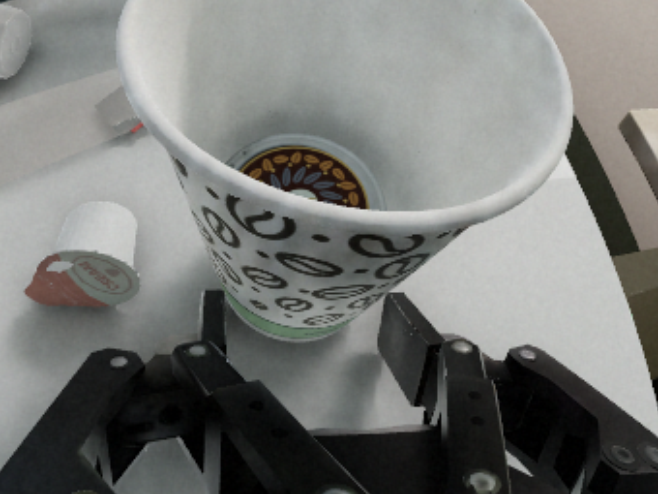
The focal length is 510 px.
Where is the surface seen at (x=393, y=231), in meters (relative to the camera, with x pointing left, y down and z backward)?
(-0.009, -0.002, -0.069)

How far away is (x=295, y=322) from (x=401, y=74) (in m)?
0.077

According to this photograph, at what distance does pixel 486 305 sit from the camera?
0.645 feet

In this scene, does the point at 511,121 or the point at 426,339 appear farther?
the point at 426,339

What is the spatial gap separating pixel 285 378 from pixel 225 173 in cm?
11.7

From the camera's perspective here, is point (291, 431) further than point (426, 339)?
No

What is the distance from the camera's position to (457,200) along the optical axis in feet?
0.421

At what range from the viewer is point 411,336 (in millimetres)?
148

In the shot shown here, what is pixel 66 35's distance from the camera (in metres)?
0.229

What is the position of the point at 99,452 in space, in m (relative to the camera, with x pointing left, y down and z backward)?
(0.043, 0.041, -0.086)

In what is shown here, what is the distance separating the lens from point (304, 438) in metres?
0.084

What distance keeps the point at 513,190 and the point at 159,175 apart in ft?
0.521

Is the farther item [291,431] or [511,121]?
[511,121]

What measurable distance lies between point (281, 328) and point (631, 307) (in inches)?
42.77

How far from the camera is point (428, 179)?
149 mm

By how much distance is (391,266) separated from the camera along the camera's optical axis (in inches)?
3.80

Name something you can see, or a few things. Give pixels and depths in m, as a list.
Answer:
- paper cup [331, 62]: 0.145 m
- white capsule [0, 37]: 0.182 m
- creamer cup [80, 250]: 0.142 m
- small plastic bag [45, 128]: 0.195 m

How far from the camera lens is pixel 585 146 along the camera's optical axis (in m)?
1.492
